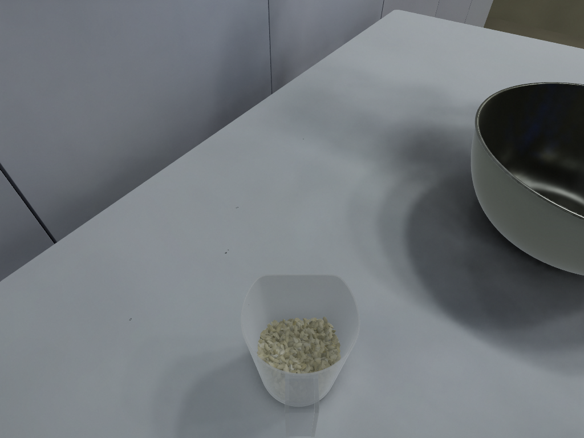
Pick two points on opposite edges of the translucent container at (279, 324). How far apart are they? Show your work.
True span ≈ 5.2 cm
Opposite edges: (251, 355), (348, 355)
Span in pixels = 348 − 251 = 97 px
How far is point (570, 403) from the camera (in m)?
0.254
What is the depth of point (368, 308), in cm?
30.3
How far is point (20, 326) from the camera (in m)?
0.291
